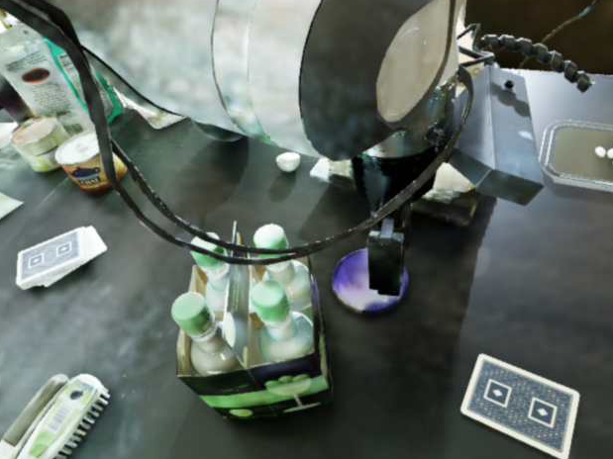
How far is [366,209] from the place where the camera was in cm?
57.1

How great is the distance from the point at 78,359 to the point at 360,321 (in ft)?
1.071

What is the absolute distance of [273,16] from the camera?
6.31 inches

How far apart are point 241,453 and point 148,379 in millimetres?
137

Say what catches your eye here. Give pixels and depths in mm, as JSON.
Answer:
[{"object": "white scrub brush", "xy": [76, 398], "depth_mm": 435}, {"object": "single playing card", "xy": [544, 408], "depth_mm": 375}]

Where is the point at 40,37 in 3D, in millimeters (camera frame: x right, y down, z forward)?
(-423, -307, 688)

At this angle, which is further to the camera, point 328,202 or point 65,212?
point 65,212

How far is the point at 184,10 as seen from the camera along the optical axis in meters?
0.184

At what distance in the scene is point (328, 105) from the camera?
167 millimetres

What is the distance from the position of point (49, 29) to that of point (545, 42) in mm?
1289

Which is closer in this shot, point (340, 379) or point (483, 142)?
point (483, 142)

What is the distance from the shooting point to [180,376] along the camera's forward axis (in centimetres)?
33.7

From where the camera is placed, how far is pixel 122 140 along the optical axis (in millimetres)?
787

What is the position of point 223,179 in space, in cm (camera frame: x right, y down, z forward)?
(-12.8, -7.8, 66.4)

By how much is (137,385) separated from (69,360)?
0.099 metres

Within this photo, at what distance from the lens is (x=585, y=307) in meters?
0.430

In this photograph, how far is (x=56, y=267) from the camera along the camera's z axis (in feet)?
1.879

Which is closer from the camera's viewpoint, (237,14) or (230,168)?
(237,14)
